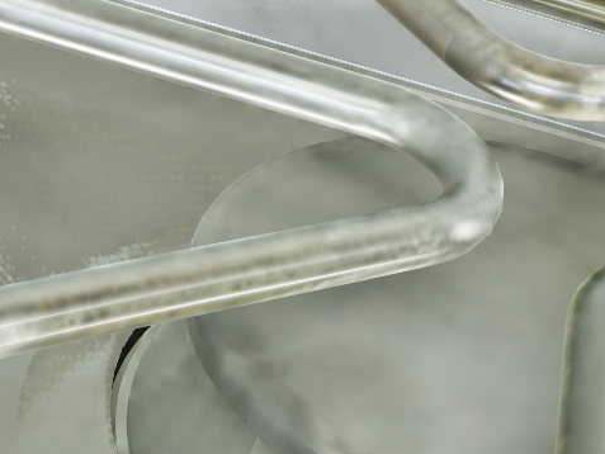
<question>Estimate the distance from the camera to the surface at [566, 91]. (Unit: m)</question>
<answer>0.332</answer>
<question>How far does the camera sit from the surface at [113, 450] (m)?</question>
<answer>0.327</answer>
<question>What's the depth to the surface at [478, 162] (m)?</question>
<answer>0.307</answer>
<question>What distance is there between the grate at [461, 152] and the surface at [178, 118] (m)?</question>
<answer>0.109</answer>
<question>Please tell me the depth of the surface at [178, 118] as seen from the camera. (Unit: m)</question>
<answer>0.411</answer>
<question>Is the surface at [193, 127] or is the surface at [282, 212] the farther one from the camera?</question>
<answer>surface at [193, 127]</answer>
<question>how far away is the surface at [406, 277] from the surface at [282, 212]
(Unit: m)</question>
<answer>0.019</answer>
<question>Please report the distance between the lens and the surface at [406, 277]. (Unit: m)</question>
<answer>0.328</answer>
